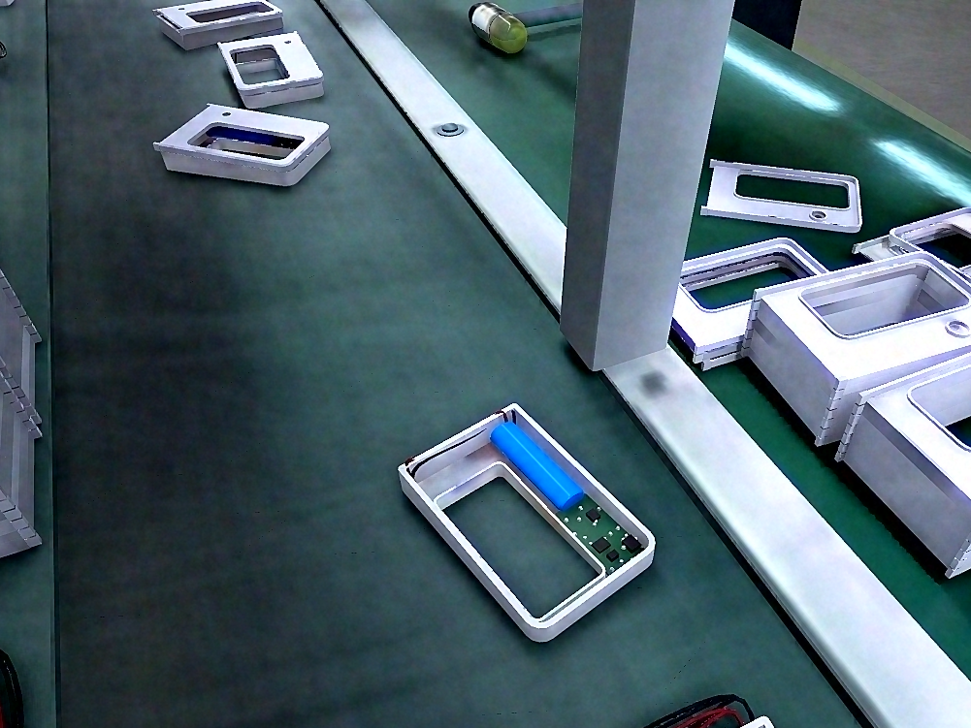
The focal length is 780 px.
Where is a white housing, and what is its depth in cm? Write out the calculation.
Position in the image: (435, 471)
Edges: (466, 565), (581, 467)
Size in pixels = √((581 - 466)² + (565 - 467)²) = 151 px
True size ≈ 6.4 cm
Depth = focal length × true size / size in pixels = 780 × 6.4 / 151 = 33.1 cm
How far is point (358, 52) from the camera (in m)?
0.690
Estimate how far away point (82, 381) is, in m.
0.387
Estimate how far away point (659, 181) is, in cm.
32.3
